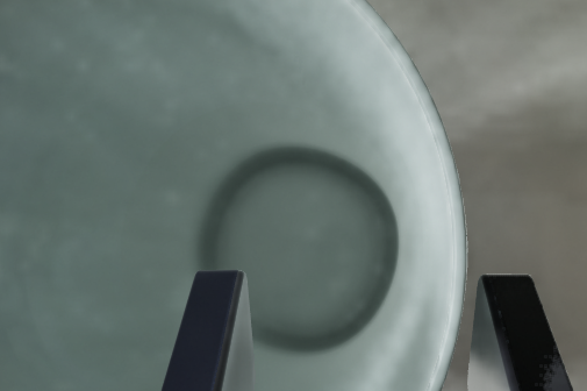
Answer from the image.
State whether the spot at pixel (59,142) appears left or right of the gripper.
The spot at pixel (59,142) lies to the gripper's left.
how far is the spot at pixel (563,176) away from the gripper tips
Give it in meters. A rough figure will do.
The gap between the jaw tips and the spot at pixel (563,176) is about 0.13 meters.
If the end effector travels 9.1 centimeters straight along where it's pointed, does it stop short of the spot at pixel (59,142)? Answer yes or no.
no
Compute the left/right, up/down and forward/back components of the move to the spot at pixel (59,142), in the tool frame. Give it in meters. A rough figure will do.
In the gripper's own frame, the offset from the fingertips to the spot at pixel (59,142) is 0.06 meters to the left, 0.01 meters up and 0.05 meters forward.
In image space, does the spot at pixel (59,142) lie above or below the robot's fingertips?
The spot at pixel (59,142) appears above the robot's fingertips in the frame.
